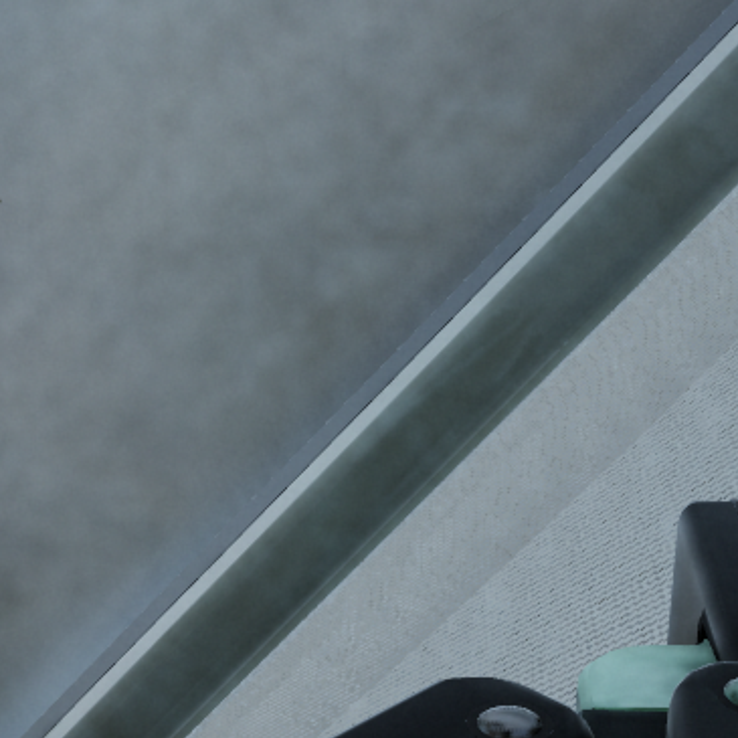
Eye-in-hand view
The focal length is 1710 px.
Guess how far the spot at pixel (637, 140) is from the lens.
about 0.381 metres
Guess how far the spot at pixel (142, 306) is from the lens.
about 0.454 metres
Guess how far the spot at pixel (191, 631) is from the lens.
about 0.414 metres
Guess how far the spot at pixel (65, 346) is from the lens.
about 0.459 metres
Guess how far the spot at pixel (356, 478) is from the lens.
about 0.398 metres
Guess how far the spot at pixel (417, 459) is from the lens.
about 0.391 metres
